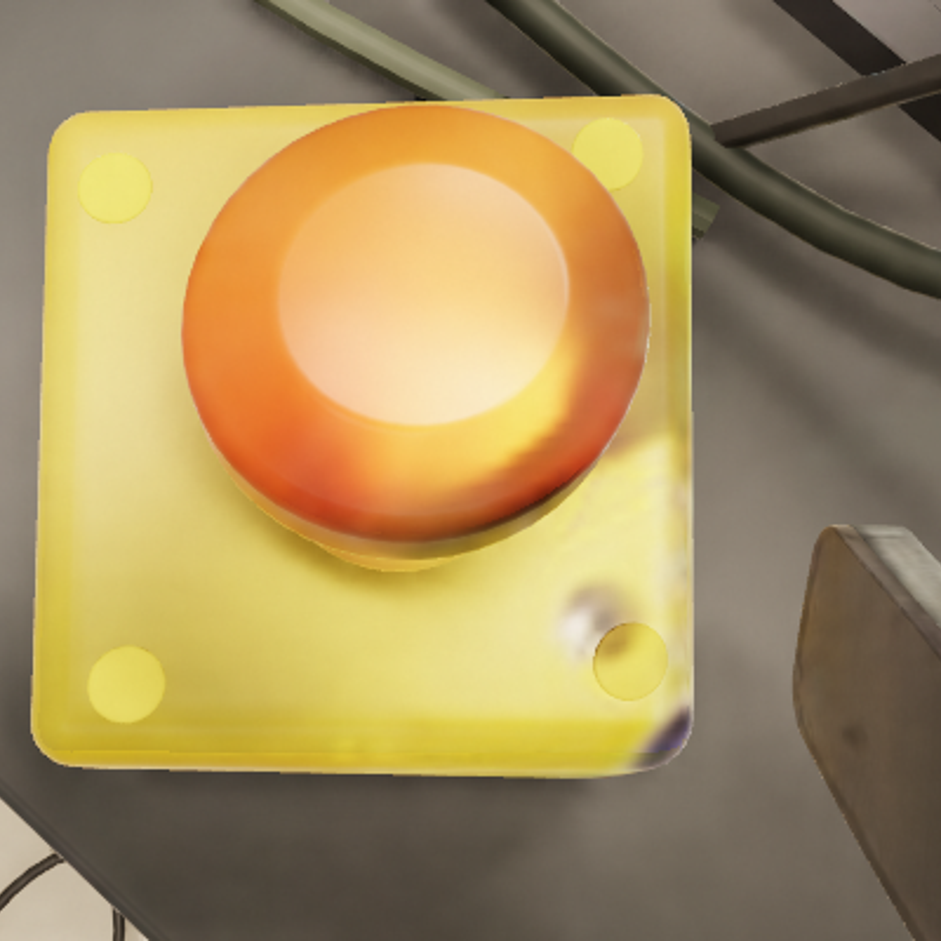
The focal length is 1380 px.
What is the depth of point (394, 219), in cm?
11.1
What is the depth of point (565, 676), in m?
0.142
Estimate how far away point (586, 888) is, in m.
0.191
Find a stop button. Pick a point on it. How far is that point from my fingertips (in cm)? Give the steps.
Where the fingertips would meet: pixel (338, 552), depth ≈ 14.0 cm
Stop button: pixel (267, 497), depth ≈ 11.4 cm
Ahead = object depth - fingertip depth = 11.4 - 14.0 = -2.6 cm
Right of the fingertips ≈ -0.7 cm
Down from the fingertips ≈ -0.6 cm
Total distance = √(ahead² + right² + down²) = √((-2.6)² + (-0.7)² + (-0.6)²) = 2.8 cm
